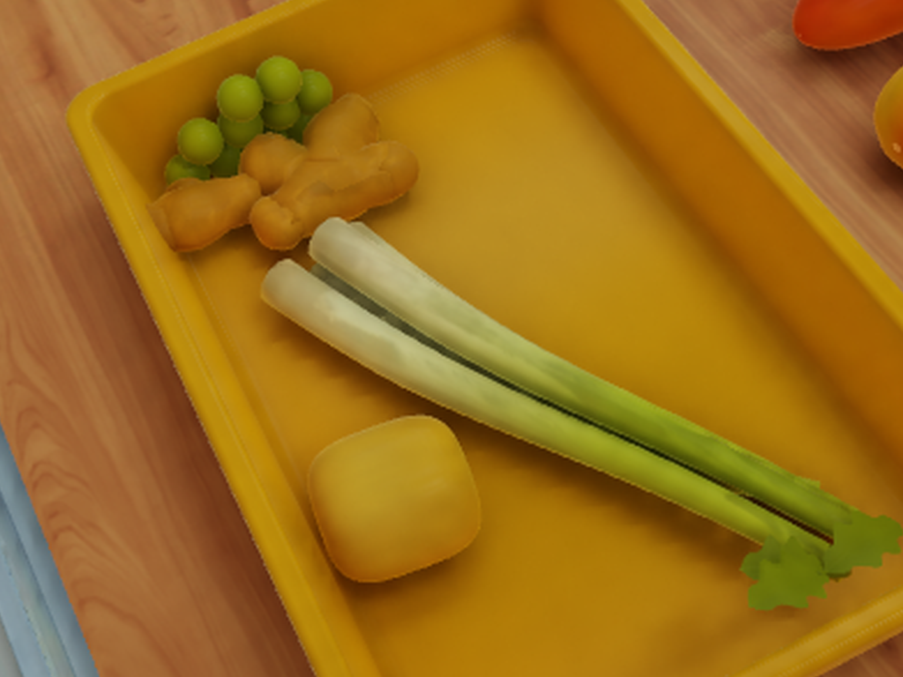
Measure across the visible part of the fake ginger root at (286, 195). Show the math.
Actual size ~ 5.4 cm
Edges: (258, 134), (306, 237)
Size in the image = sqrt((306 - 258)**2 + (237 - 134)**2) = 114 px
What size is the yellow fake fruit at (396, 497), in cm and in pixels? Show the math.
Actual size ~ 6.0 cm
Edges: (317, 524), (470, 473)
Size in the image = sqrt((470 - 317)**2 + (524 - 473)**2) = 161 px
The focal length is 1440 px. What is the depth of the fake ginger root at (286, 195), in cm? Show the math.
Depth = focal length * actual size / size in the image = 1440 * 5.4 / 114 = 68.2 cm
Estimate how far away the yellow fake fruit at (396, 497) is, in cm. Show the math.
Depth = focal length * actual size / size in the image = 1440 * 6.0 / 161 = 53.7 cm
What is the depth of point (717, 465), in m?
0.539
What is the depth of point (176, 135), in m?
0.685
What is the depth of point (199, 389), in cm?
55.4
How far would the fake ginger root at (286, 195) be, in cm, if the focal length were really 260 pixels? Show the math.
Depth = focal length * actual size / size in the image = 260 * 5.4 / 114 = 12.3 cm
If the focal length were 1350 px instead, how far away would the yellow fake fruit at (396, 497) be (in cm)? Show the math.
Depth = focal length * actual size / size in the image = 1350 * 6.0 / 161 = 50.3 cm
